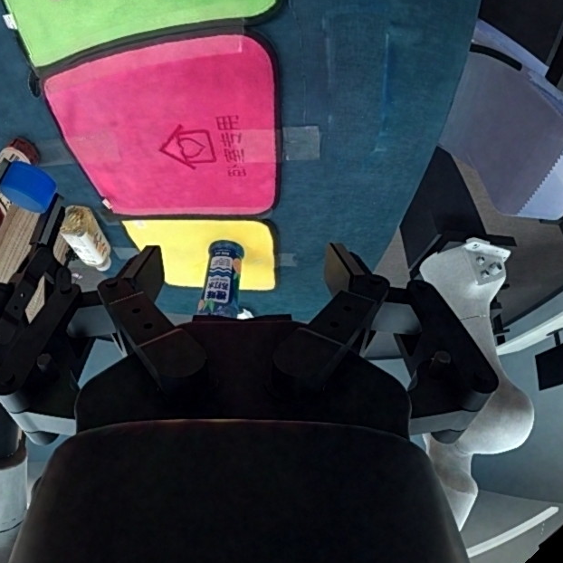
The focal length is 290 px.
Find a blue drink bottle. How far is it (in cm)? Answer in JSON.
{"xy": [230, 256], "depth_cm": 52.1}
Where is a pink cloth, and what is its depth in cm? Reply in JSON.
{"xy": [187, 141], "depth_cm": 34.8}
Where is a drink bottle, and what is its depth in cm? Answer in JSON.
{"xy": [89, 232], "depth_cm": 48.8}
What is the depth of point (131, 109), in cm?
30.8
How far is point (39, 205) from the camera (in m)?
0.152
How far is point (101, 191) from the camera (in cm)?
44.0
